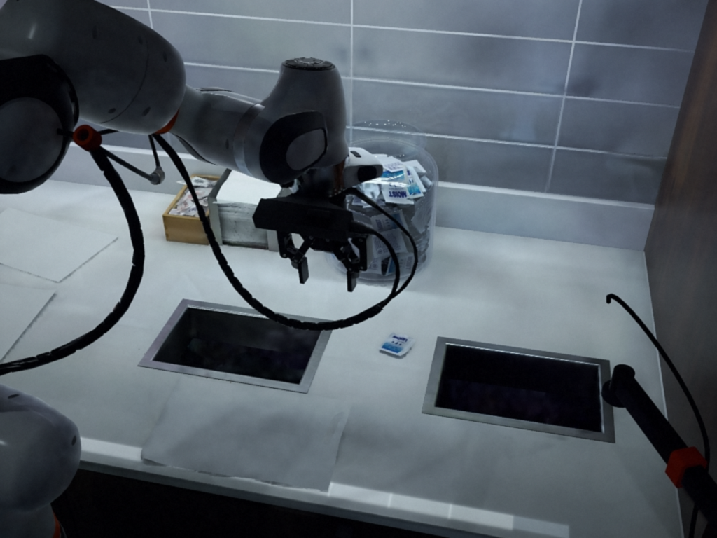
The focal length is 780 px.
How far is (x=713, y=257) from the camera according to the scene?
1062mm

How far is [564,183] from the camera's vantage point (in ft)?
5.08

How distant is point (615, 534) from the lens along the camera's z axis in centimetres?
102.8

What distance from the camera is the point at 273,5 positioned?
147.0 cm

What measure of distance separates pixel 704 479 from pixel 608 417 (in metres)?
0.49

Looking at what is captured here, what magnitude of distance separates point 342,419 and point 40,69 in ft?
2.38

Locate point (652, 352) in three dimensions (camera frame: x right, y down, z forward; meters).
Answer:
(0.497, 0.142, 1.327)

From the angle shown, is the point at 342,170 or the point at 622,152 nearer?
the point at 342,170

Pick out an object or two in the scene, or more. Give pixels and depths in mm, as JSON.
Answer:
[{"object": "white rectangular sheet", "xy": [245, 423], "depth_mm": 1178}, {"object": "white sachet", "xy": [399, 348], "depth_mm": 1319}]

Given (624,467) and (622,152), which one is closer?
(624,467)

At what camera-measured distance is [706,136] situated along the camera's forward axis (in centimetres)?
119.4

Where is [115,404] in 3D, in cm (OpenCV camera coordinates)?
(-37.6, 21.0, 121.5)

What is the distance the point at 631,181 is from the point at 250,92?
774 millimetres

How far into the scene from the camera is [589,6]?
1.35m

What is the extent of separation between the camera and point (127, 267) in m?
1.52

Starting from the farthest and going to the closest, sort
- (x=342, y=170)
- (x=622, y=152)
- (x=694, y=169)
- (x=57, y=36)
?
(x=622, y=152), (x=694, y=169), (x=342, y=170), (x=57, y=36)

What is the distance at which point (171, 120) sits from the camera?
3.054ft

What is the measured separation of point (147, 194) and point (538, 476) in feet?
3.53
